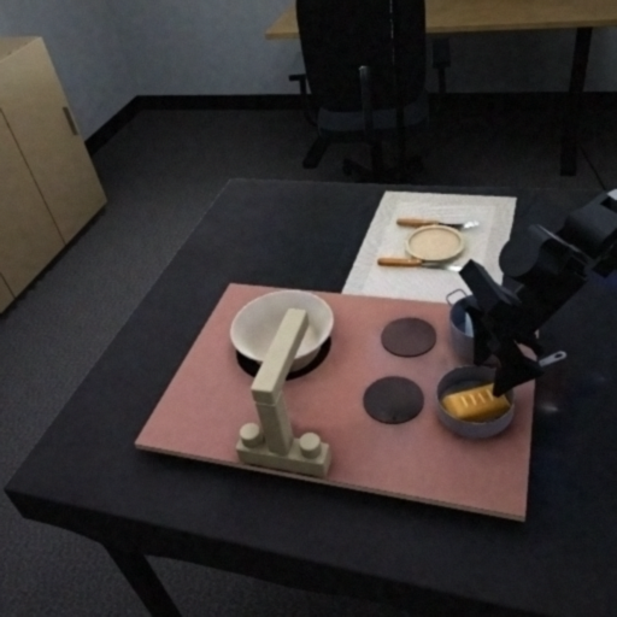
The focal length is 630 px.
Is the fork at pixel column 422, row 224 less than 2.4 m away from where the picture was taken?
Options: No | Yes

Yes

Tell me: the pink play kitchen board at pixel column 341, row 411 or the beige round plate at pixel column 435, row 241, which is nearer the camera?
Options: the pink play kitchen board | the beige round plate

the pink play kitchen board

Please tell me the depth of the knife at pixel column 394, row 260 as seen from the camera.
Options: 3.15 m | 2.06 m | 0.88 m | 1.34 m

1.34 m

Tell me if the surface at column 418, row 60 is nearer to the camera than 6 m.
Options: No | Yes

Yes

